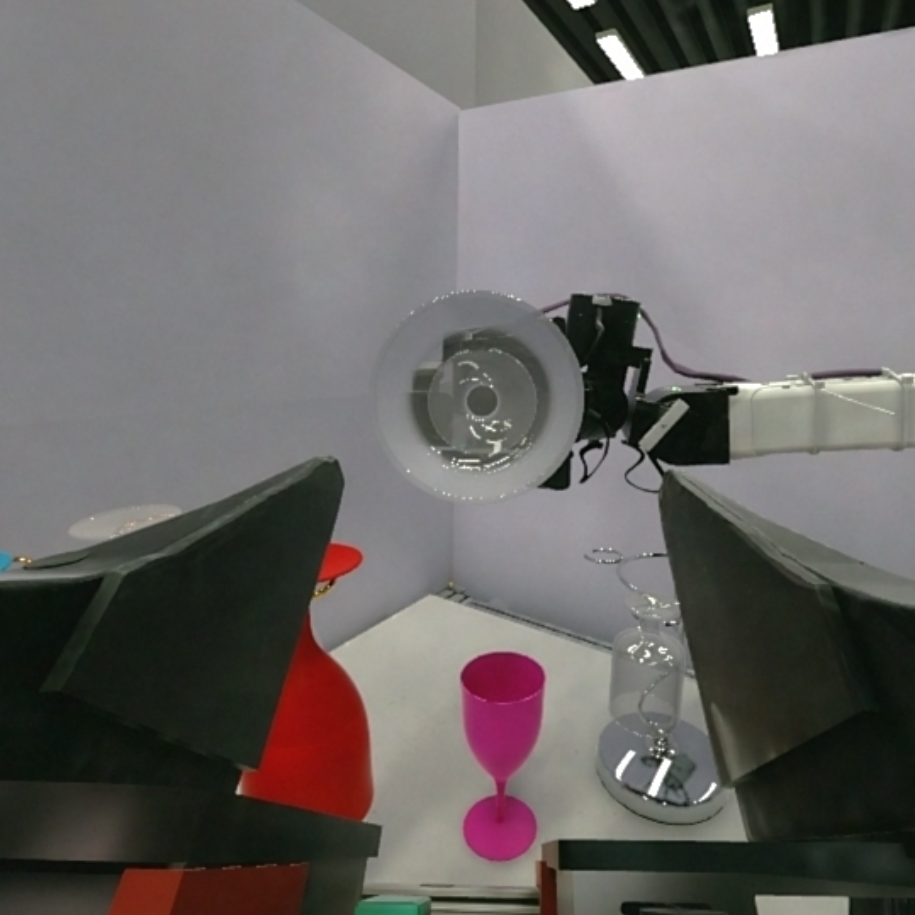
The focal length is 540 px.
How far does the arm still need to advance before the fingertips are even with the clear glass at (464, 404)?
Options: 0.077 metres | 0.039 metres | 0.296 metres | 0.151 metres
0.077 metres
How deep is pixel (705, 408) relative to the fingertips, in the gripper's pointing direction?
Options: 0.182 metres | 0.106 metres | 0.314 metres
0.182 metres
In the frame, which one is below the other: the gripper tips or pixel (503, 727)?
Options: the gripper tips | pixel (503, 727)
pixel (503, 727)
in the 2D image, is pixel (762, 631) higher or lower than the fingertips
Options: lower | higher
lower
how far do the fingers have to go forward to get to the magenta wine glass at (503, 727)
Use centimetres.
0.9 centimetres
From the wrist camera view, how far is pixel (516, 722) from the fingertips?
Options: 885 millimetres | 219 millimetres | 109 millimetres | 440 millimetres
440 millimetres
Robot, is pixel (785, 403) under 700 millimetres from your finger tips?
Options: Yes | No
Yes
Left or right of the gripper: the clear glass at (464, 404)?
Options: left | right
left
